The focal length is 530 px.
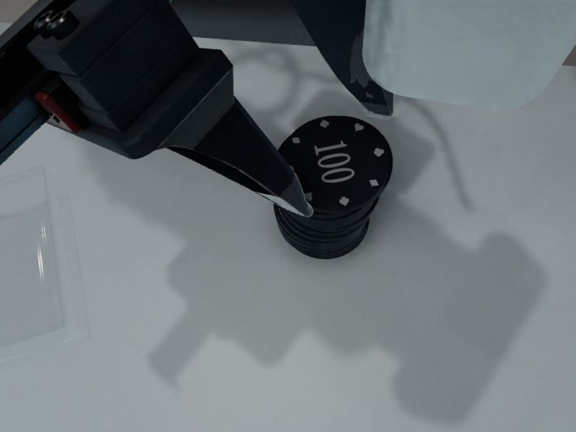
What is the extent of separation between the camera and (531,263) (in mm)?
220

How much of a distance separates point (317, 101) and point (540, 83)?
0.201 metres

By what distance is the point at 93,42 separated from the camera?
92 mm

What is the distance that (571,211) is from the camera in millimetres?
228

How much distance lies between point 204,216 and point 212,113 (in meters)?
0.126

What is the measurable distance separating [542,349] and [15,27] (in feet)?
0.670

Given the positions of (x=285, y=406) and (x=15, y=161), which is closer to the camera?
(x=285, y=406)

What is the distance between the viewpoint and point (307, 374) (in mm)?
208

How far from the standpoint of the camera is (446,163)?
241 millimetres

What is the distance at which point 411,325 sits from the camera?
0.213 meters

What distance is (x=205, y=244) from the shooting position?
233mm

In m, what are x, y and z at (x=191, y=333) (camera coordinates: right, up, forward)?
(-0.040, -0.049, 0.217)

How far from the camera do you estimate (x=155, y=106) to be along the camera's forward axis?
0.333 ft

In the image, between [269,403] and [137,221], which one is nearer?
[269,403]

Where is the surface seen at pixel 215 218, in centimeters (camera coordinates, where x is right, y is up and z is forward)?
(-3.3, -0.1, 23.8)

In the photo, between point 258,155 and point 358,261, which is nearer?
point 258,155

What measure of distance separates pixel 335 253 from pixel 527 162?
3.83 inches
